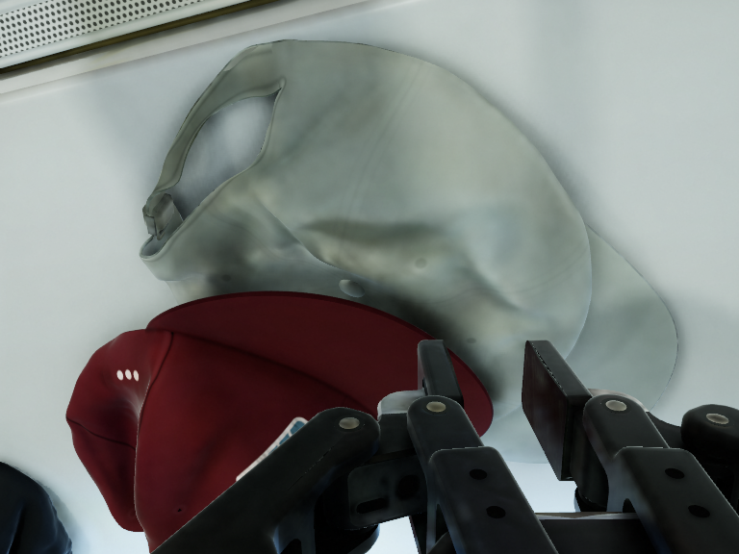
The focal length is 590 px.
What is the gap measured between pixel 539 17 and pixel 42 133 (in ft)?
0.768

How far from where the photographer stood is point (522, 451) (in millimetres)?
366

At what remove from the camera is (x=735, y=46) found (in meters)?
0.223

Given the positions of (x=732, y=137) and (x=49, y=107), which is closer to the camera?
(x=732, y=137)

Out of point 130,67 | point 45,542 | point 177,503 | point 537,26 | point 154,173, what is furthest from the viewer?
point 45,542

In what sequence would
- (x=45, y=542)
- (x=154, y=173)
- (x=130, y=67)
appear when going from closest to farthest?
(x=130, y=67), (x=154, y=173), (x=45, y=542)

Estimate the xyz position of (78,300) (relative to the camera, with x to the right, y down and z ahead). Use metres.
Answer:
(-0.174, 0.014, 0.350)

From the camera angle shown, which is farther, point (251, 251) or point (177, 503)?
point (177, 503)

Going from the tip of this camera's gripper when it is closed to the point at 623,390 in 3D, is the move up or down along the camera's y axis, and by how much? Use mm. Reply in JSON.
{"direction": "down", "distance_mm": 35}

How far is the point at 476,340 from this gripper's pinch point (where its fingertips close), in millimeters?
121

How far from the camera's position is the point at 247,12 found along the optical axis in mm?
419

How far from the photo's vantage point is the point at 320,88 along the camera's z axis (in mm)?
245

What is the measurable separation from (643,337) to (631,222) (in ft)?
0.216

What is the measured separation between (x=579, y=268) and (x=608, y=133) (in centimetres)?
5.9

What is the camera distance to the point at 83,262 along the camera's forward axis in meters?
0.331

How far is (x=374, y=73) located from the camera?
0.237 metres

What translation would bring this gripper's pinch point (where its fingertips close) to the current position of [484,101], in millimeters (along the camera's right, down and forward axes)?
(15, -100, 72)

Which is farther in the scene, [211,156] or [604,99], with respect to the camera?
[211,156]

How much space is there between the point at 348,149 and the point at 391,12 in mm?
57

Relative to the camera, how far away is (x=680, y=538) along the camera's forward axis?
0.078 m

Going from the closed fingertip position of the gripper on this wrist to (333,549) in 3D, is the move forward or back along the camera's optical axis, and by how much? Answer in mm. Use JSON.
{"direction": "back", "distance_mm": 54}

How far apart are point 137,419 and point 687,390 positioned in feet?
1.069

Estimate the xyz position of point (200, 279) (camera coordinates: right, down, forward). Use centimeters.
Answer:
(-8.4, 0.1, 29.1)

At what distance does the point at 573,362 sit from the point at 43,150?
0.291 meters

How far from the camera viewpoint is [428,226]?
239 millimetres

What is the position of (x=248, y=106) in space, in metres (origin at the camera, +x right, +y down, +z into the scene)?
(-0.054, -0.077, 0.263)

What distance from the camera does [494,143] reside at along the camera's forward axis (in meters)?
0.236
